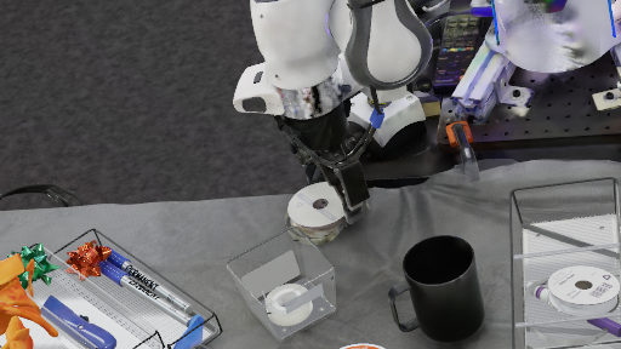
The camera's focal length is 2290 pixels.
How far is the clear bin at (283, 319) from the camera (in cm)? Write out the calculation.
Real size ≈ 11.6 cm
Edge pixels: (265, 240), (313, 324)
Size in the image = √((313 - 265)² + (324 - 240)²) = 97 px
Distance = focal length × real size / size in the image = 2290 × 11.6 / 97 = 273.9 cm
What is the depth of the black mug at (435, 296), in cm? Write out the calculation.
Real size ≈ 12.1 cm
Edge pixels: (424, 239), (444, 344)
Size in the image = √((444 - 424)² + (344 - 239)²) = 107 px
Distance = focal length × real size / size in the image = 2290 × 12.1 / 107 = 259.0 cm
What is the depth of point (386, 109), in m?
2.893
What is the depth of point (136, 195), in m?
4.110
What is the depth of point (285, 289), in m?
2.729
